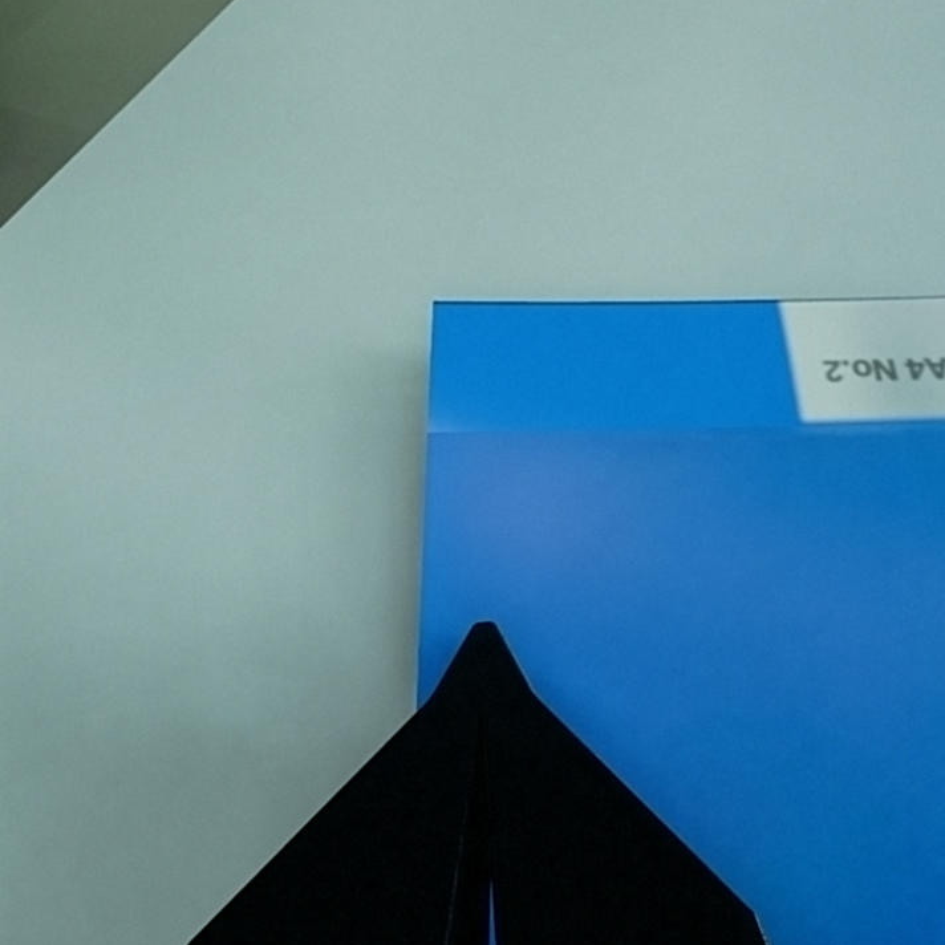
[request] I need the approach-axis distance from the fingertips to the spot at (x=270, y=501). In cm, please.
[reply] 5.7 cm or so.
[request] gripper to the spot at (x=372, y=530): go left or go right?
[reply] Left, I think.
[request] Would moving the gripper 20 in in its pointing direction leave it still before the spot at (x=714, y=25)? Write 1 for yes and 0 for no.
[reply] 0
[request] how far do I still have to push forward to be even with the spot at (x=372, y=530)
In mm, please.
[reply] 50 mm.
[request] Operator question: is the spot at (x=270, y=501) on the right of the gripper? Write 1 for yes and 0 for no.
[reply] 0
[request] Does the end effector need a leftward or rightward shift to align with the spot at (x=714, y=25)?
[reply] Hmm, right.
